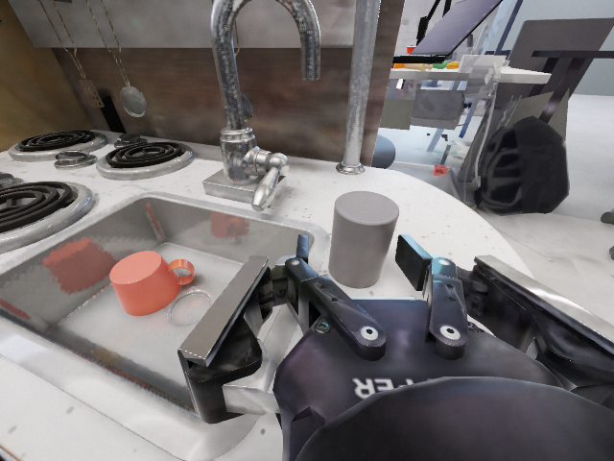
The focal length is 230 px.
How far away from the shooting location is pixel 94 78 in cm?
44.2

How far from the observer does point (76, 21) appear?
1.176 feet

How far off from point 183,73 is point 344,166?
0.306 metres

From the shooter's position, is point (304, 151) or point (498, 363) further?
point (304, 151)

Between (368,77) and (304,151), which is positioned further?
(304,151)

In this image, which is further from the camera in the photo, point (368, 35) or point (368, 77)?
point (368, 77)

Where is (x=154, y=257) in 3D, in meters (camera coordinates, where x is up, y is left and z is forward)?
(-0.028, 0.156, 0.236)

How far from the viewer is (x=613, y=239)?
1101 millimetres

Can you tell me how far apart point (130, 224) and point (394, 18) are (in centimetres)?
38.3

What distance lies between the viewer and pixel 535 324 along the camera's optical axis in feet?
0.275

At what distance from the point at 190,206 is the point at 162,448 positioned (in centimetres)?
21.9

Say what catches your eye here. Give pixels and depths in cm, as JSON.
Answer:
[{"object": "tap lever", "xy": [270, 163], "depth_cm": 25.0}, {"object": "orange cup", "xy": [136, 292], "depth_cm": 21.6}, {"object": "hanging utensil", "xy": [134, 107], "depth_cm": 37.4}, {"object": "hanging spatula", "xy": [88, 84], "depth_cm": 38.0}, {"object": "laptop", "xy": [463, 18], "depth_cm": 69.0}, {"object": "faucet", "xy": [231, 88], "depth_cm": 22.0}]

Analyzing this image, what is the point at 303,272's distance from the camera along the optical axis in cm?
11.1

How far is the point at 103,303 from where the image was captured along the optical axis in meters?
0.241

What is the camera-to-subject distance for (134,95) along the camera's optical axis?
36.7 centimetres

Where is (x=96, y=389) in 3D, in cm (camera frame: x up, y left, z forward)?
(-8.4, 11.1, 12.2)

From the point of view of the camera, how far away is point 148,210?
290 millimetres

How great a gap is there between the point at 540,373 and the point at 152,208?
0.352 m
